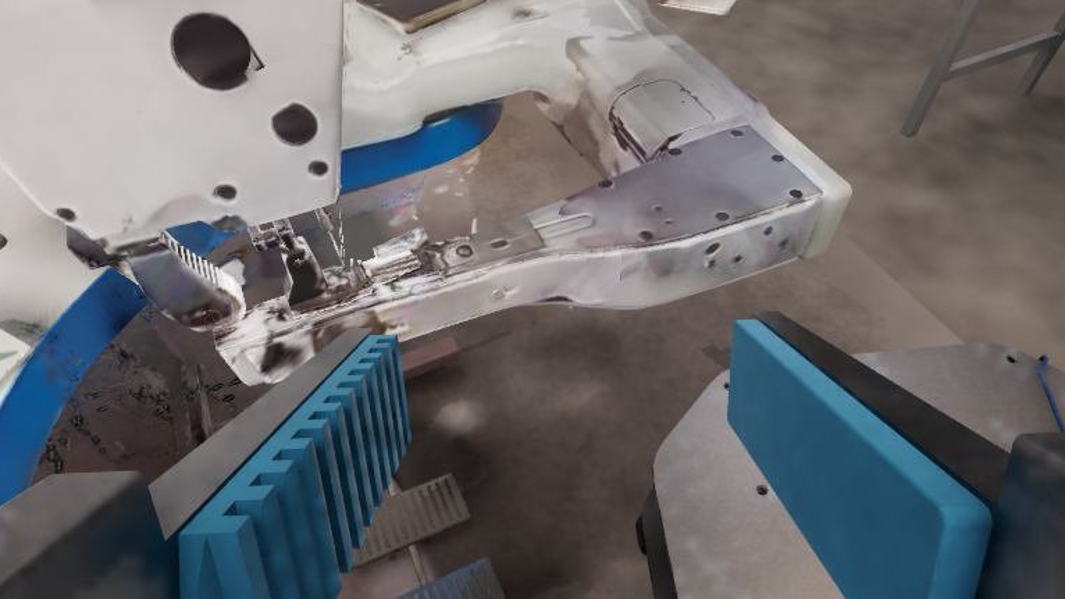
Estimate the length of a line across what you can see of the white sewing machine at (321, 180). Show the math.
True span ≈ 41.3 cm
Edge pixels: (14, 180), (846, 180)
Apparent span = 846 − 14 = 832 px
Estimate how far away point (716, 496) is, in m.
0.670
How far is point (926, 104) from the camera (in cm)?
161.0
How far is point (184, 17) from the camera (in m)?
0.180
